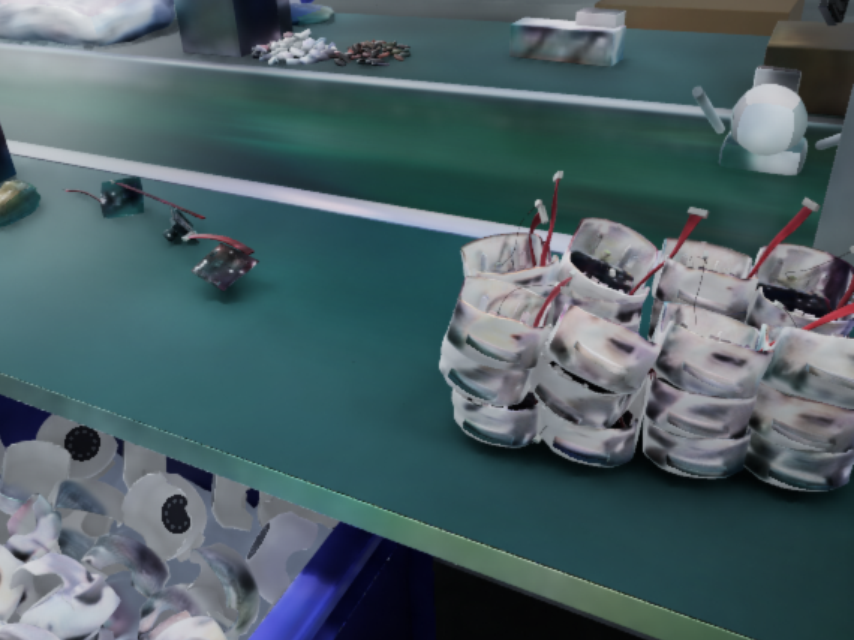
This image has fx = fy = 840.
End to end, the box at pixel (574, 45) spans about 20.1 cm.
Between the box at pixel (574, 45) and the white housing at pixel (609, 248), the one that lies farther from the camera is the box.
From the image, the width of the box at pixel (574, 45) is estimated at 7.0 cm.
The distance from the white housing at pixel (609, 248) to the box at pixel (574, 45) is 87.5 cm.
